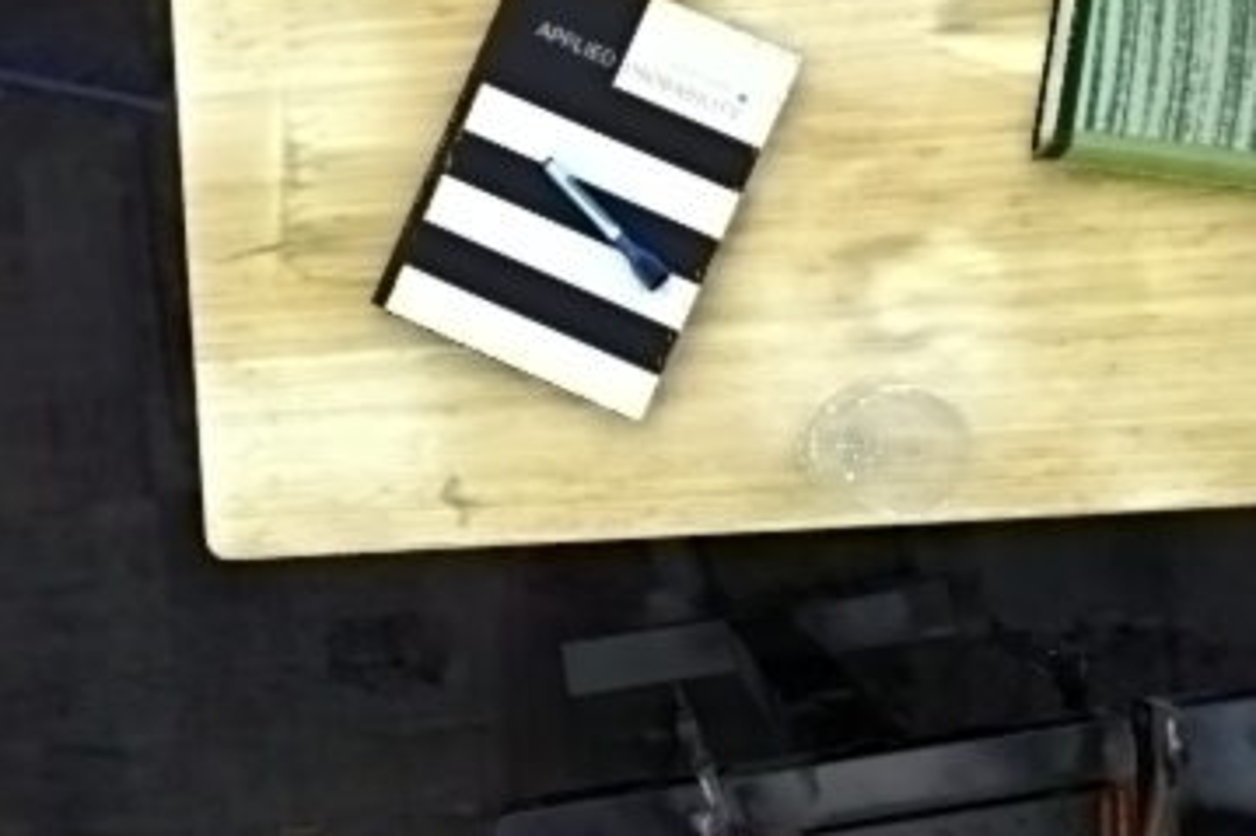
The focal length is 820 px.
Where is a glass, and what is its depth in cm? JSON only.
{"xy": [928, 466], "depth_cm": 52.3}
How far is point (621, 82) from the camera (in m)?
0.587
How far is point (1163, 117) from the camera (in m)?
0.565
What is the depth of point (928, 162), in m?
0.603
